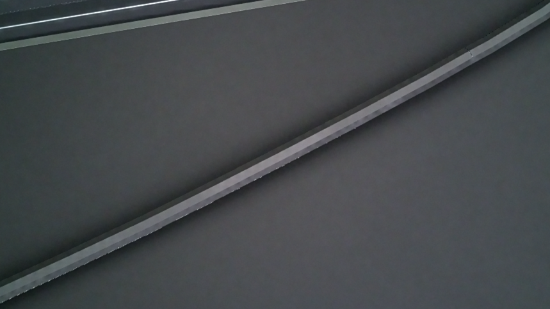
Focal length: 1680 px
Query: In this picture, how far from the camera is the thin dark strip at (4, 293)?
Result: The thin dark strip at (4, 293) sits about 50.1 cm away.
Query: Is pixel (515, 120) more than 100 cm from where the picture was taken?
Result: No.
Query: Distance of pixel (419, 58) from the lens?
Result: Depth: 55.4 cm.
Query: camera to pixel (486, 145) distance pls
Result: Maybe 54.3 cm.
Query: What distance is pixel (72, 157) from the camera at?
Result: Looks like 52.8 cm.
Query: So is pixel (387, 274) further from the camera than 110 cm, would you say?
Result: No.
Query: depth from camera for pixel (52, 286)
Result: Its depth is about 51.0 cm.
